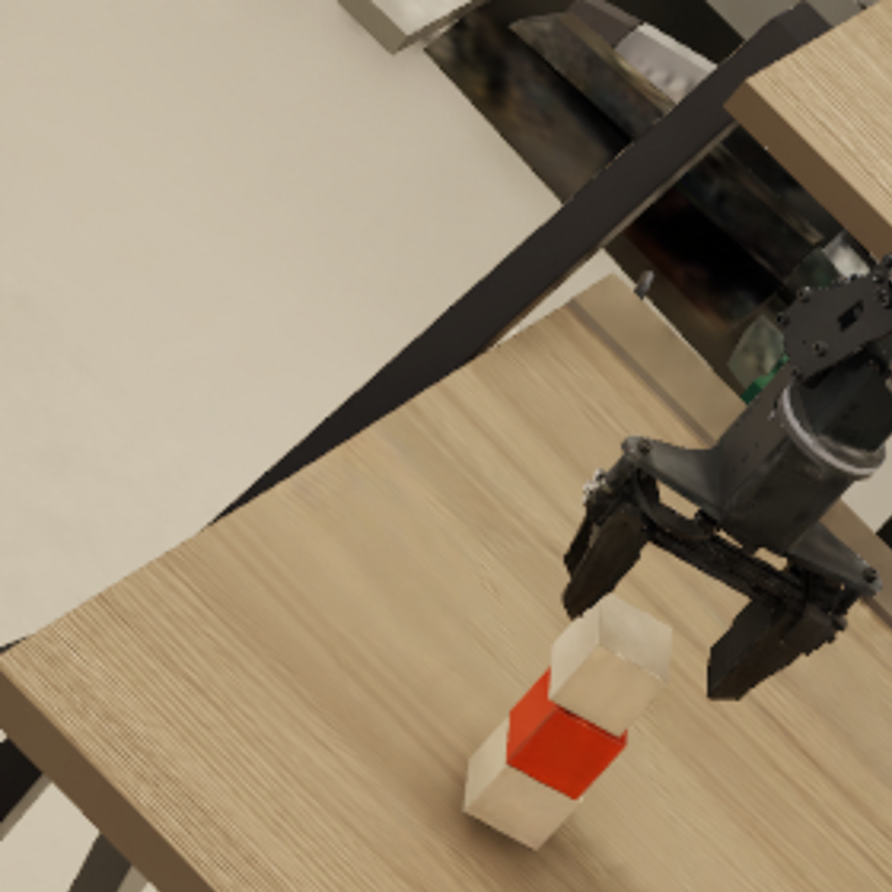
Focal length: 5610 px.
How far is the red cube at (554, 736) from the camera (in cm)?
204.5
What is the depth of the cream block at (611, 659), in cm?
191.6
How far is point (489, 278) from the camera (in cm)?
211.5
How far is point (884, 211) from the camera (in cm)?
208.6
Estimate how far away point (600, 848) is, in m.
1.96
